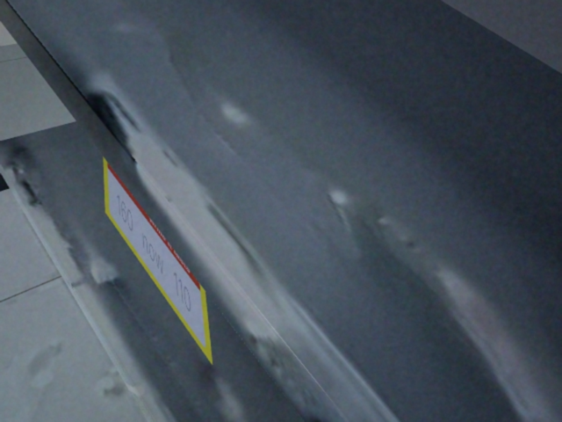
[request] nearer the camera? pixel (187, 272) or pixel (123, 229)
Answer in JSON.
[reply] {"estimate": "pixel (187, 272)"}
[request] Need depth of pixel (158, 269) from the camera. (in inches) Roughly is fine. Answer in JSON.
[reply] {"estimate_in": 12}
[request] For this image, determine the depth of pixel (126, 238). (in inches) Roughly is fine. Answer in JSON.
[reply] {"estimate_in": 13}
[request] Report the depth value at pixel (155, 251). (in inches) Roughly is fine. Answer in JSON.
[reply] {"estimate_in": 12}
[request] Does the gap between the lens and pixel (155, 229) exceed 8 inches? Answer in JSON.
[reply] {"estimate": true}
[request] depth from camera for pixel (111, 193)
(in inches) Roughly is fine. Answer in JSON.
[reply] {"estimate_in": 13}
